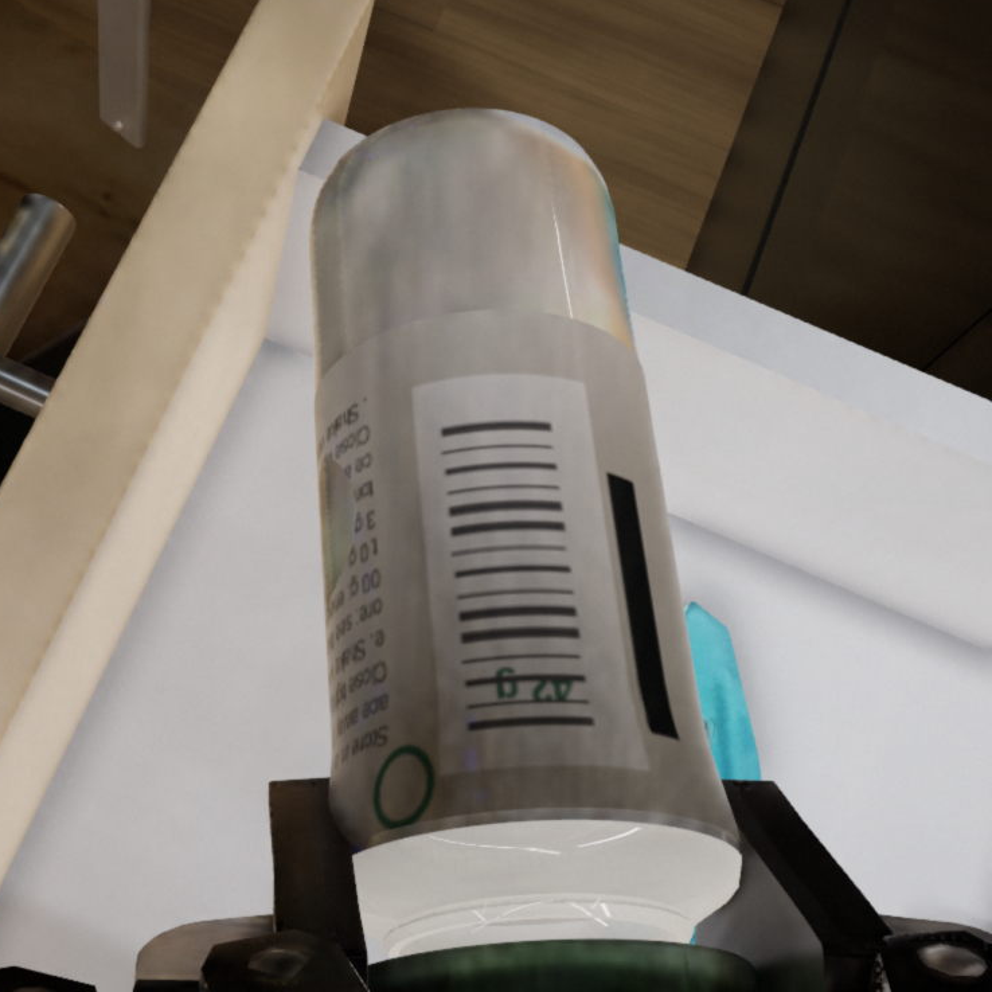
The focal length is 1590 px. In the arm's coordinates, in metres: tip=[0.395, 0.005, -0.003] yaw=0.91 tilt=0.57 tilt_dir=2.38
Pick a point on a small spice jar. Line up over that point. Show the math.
Small spice jar: at (475, 334)
Spot straight below the gripper: (496, 865)
Gap right in the picture ~ -0.007 m
Gap up in the picture ~ 0.049 m
Picture right, in the arm's axes = (cos(yaw), sin(yaw)) = (cos(0.91), sin(0.91)) = (0.614, 0.790)
Picture up, in the arm's axes = (-sin(yaw), cos(yaw)) = (-0.790, 0.614)
Move = gap right * picture right + gap up * picture up = -0.007 * (0.614, 0.790) + 0.049 * (-0.790, 0.614) = (-0.043, 0.025) m
Goal = tip + move = (0.395, 0.005) + (-0.043, 0.025) = (0.352, 0.030) m
Distance to move = sqrt((-0.043)**2 + 0.025**2) = 0.050 m
Lined up before the move (within 0.02 m)? 0.050 >= 0.02, so no
